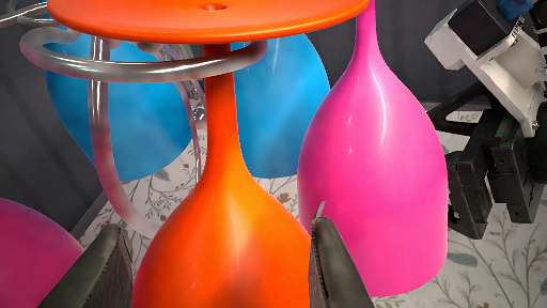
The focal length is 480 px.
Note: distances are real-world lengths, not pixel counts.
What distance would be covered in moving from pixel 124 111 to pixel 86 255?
8.67 inches

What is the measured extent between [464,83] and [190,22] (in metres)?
0.618

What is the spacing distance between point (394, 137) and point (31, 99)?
1.538 ft

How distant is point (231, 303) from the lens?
13.7cm

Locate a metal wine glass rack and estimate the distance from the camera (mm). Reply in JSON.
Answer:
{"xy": [48, 61], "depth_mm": 95}

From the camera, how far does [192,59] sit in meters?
0.095

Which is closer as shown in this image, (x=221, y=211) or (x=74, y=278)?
(x=74, y=278)

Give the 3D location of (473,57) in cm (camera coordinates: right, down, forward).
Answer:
(12.7, -6.1, 30.7)

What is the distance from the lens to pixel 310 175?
23.7 centimetres

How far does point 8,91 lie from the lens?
51.9 cm

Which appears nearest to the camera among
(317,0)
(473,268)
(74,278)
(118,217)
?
(74,278)

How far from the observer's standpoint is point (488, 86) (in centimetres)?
30.9

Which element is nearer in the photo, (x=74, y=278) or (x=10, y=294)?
(x=74, y=278)

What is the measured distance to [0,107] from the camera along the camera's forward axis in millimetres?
512

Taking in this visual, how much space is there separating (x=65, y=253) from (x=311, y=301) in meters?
0.115

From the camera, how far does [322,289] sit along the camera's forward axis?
83 mm

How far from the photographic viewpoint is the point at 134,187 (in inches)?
24.12

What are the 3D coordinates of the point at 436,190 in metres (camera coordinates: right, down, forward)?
(0.077, 0.017, 0.230)
